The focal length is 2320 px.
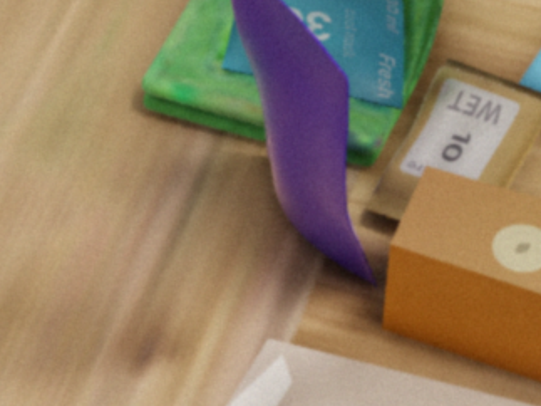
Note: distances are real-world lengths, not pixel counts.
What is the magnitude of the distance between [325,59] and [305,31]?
0.066ft

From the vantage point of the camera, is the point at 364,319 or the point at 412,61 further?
the point at 412,61

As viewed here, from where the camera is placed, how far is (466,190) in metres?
1.290

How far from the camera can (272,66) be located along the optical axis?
1283mm

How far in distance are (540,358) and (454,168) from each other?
0.448 ft

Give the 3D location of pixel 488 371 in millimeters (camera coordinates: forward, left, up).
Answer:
(1305, -123, -95)

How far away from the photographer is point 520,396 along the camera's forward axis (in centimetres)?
129.4

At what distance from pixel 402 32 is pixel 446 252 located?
216 mm

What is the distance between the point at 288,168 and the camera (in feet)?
4.355

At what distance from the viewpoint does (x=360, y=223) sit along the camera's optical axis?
1373mm

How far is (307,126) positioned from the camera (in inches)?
50.17

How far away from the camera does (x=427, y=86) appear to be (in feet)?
4.734

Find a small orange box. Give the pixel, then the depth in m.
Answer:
(489, 281), 1.254 m

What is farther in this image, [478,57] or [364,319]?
[478,57]

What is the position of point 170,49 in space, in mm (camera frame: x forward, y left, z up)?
(1424, 61, 94)

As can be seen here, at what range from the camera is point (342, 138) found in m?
1.228

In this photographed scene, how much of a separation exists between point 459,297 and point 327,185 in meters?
0.096
